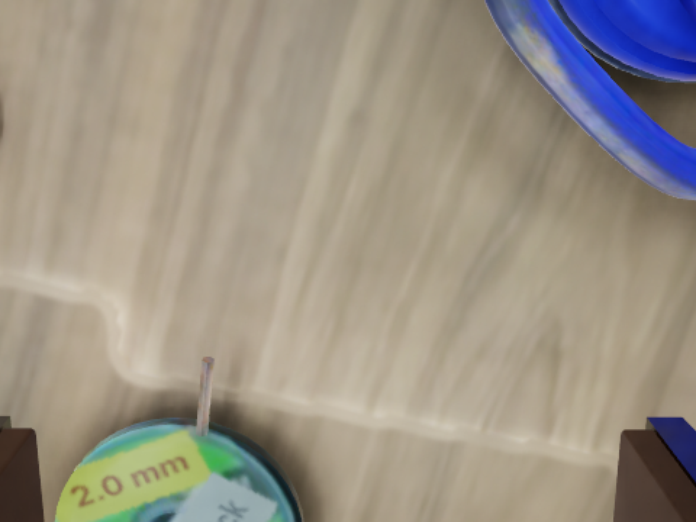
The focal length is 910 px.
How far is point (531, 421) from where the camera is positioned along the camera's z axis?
0.591 ft

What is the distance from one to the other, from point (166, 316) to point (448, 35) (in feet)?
0.243

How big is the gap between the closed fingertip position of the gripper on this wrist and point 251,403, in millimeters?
84

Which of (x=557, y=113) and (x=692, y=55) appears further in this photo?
(x=557, y=113)

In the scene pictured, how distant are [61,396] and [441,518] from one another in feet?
0.262

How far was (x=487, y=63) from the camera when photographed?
16.2cm

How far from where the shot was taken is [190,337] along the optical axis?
17.5cm

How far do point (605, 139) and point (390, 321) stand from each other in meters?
0.058

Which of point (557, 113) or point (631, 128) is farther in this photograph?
point (557, 113)

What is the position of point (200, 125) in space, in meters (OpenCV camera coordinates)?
(-0.027, -0.024, 0.165)

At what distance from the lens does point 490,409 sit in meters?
0.180

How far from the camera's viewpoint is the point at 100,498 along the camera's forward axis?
0.170 m

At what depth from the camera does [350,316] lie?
0.174 m

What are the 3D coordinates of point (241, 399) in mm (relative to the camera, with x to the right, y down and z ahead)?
(-21, 27, 178)

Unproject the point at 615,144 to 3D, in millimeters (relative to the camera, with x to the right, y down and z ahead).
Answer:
(39, -17, 134)

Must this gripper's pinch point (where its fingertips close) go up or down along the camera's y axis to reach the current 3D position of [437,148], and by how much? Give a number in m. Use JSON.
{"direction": "up", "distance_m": 0.045}

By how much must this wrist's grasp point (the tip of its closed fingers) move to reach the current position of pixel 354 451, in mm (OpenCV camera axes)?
(3, 14, 85)

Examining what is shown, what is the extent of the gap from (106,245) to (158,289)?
1.3 cm

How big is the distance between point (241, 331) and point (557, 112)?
0.235ft

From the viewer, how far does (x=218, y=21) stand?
160 millimetres

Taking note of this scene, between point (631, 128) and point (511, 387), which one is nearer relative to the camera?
point (631, 128)

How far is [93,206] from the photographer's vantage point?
16.8 cm

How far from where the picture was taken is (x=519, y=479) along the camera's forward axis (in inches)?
7.22

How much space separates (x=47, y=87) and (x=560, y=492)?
0.413ft

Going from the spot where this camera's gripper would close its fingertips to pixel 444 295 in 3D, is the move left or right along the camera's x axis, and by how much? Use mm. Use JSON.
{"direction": "right", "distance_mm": 20}
